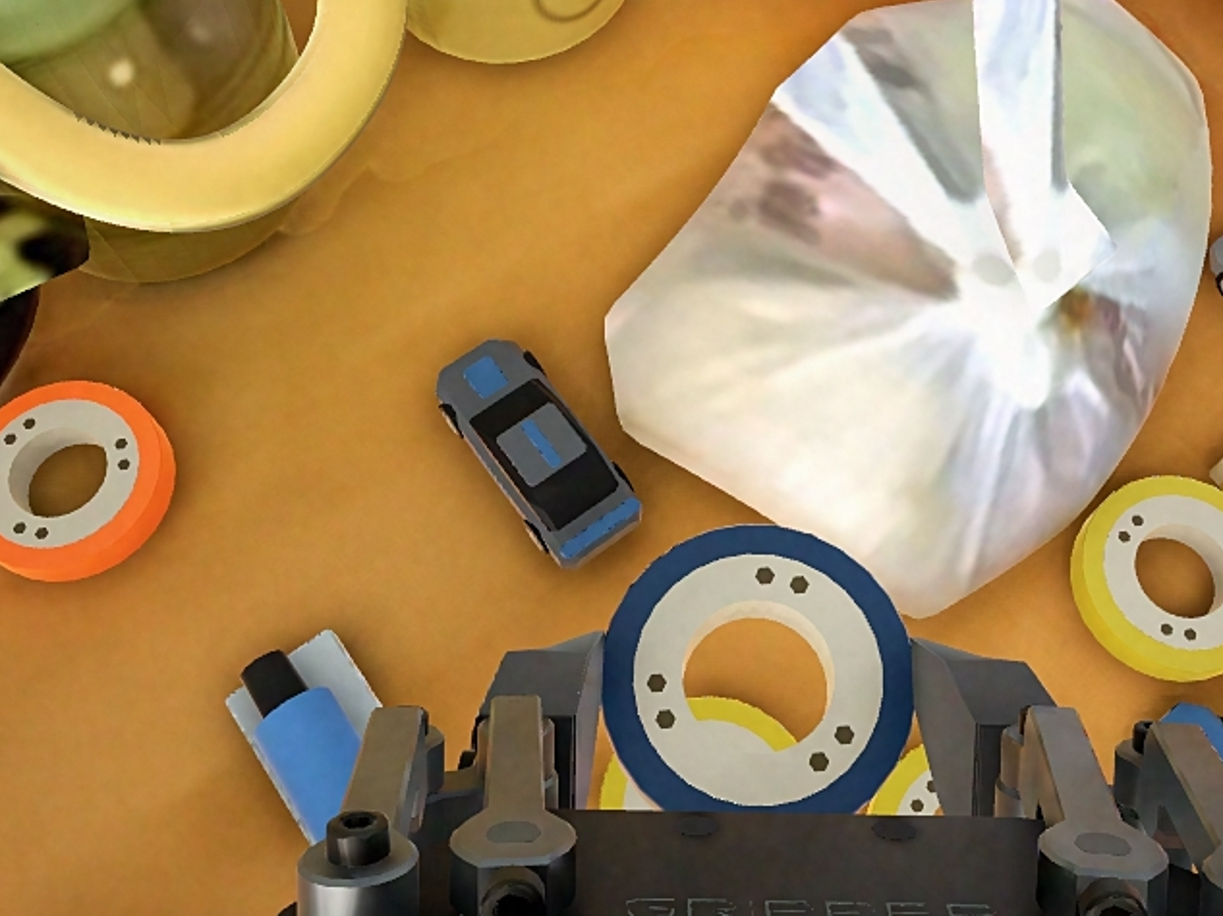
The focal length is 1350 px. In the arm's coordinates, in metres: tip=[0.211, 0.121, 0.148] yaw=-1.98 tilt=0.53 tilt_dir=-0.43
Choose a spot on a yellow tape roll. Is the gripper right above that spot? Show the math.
Yellow tape roll: at (1119, 615)
Going straight down, the gripper lands at: (730, 748)
Offset right in the picture ≈ 0.099 m
Offset up in the picture ≈ 0.035 m
Picture right, in the arm's axes = (cos(yaw), sin(yaw)) = (cos(-1.98), sin(-1.98)) = (-0.398, -0.917)
Picture up, in the arm's axes = (-sin(yaw), cos(yaw)) = (0.917, -0.398)
Move = offset right · picture right + offset up · picture up = 0.099 · (-0.398, -0.917) + 0.035 · (0.917, -0.398) = (-0.007, -0.105) m
Goal = tip + move = (0.211, 0.121) + (-0.007, -0.105) = (0.204, 0.016) m
Distance to move = √((-0.007)² + (-0.105)²) = 0.105 m
Lined up (within 0.02 m)? 0.105 ≥ 0.02, so no
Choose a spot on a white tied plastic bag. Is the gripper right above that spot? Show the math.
White tied plastic bag: at (941, 207)
Going straight down, the gripper lands at: (730, 748)
Offset right in the picture ≈ 0.050 m
Offset up in the picture ≈ 0.128 m
Picture right, in the arm's axes = (cos(yaw), sin(yaw)) = (cos(-1.98), sin(-1.98)) = (-0.398, -0.917)
Picture up, in the arm's axes = (-sin(yaw), cos(yaw)) = (0.917, -0.398)
Move = offset right · picture right + offset up · picture up = 0.050 · (-0.398, -0.917) + 0.128 · (0.917, -0.398) = (0.097, -0.097) m
Goal = tip + move = (0.211, 0.121) + (0.097, -0.097) = (0.308, 0.024) m
Distance to move = √(0.097² + (-0.097)²) = 0.137 m
Lined up (within 0.02 m)? 0.137 ≥ 0.02, so no
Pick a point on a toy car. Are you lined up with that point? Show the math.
Toy car: at (522, 441)
Going straight down, the gripper lands at: (730, 748)
Offset right in the picture ≈ -0.055 m
Offset up in the picture ≈ 0.074 m
Picture right, in the arm's axes = (cos(yaw), sin(yaw)) = (cos(-1.98), sin(-1.98)) = (-0.398, -0.917)
Picture up, in the arm's axes = (-sin(yaw), cos(yaw)) = (0.917, -0.398)
Move = offset right · picture right + offset up · picture up = -0.055 · (-0.398, -0.917) + 0.074 · (0.917, -0.398) = (0.090, 0.021) m
Goal = tip + move = (0.211, 0.121) + (0.090, 0.021) = (0.301, 0.142) m
Distance to move = √(0.090² + 0.021²) = 0.092 m
Lined up (within 0.02 m)? 0.092 ≥ 0.02, so no
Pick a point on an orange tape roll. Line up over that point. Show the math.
Orange tape roll: at (89, 530)
Going straight down, the gripper lands at: (730, 748)
Offset right in the picture ≈ -0.165 m
Offset up in the picture ≈ 0.051 m
Picture right, in the arm's axes = (cos(yaw), sin(yaw)) = (cos(-1.98), sin(-1.98)) = (-0.398, -0.917)
Picture up, in the arm's axes = (-sin(yaw), cos(yaw)) = (0.917, -0.398)
Move = offset right · picture right + offset up · picture up = -0.165 · (-0.398, -0.917) + 0.051 · (0.917, -0.398) = (0.112, 0.131) m
Goal = tip + move = (0.211, 0.121) + (0.112, 0.131) = (0.323, 0.252) m
Distance to move = √(0.112² + 0.131²) = 0.172 m
Lined up before the move (within 0.02 m)? 0.172 ≥ 0.02, so no
